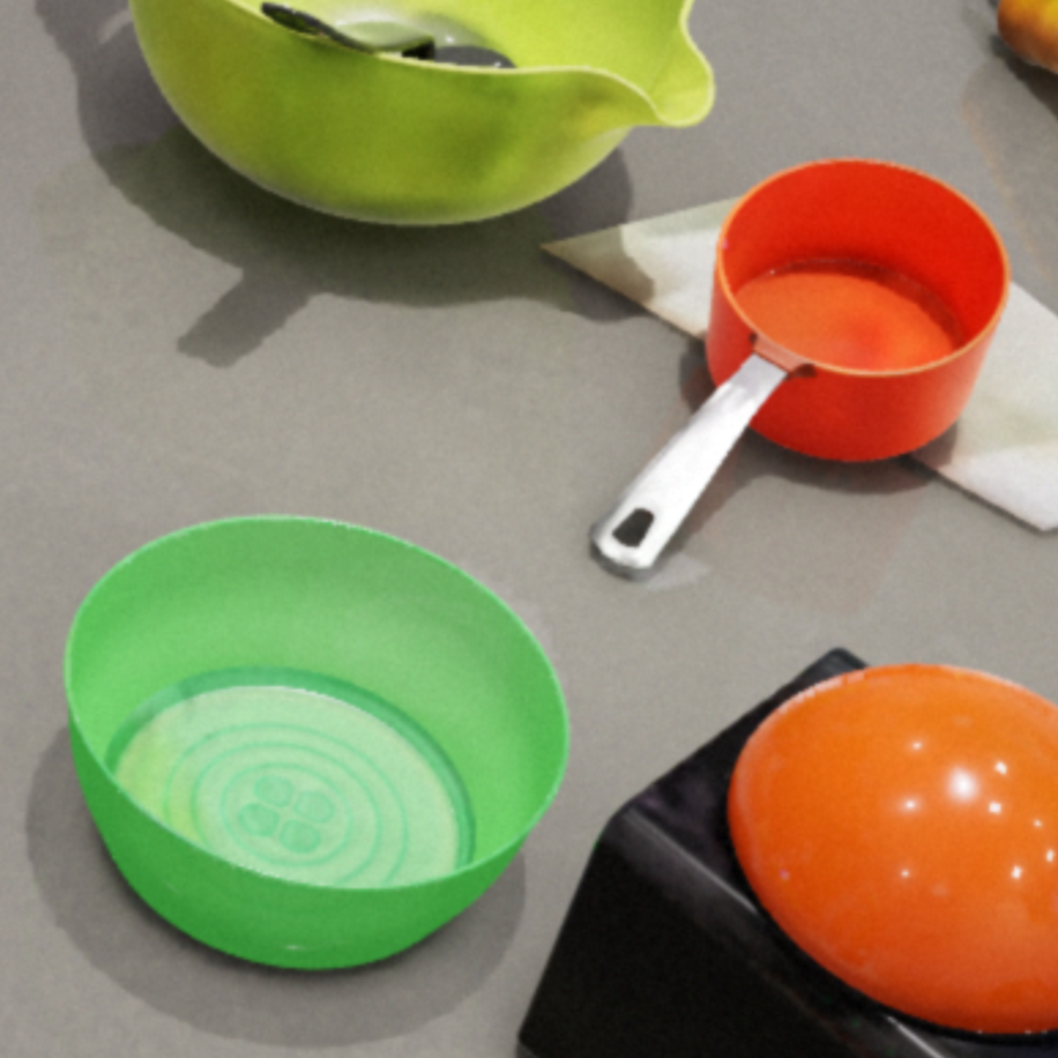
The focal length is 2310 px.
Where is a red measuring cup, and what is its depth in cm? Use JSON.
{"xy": [862, 329], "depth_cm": 74.1}
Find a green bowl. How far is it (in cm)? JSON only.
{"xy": [337, 747], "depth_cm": 58.8}
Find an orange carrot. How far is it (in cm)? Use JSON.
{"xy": [1053, 6], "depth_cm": 90.2}
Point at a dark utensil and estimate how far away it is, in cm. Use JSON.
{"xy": [373, 34], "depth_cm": 69.0}
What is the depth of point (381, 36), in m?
0.689
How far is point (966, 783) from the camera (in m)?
0.450
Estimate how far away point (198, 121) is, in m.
0.734
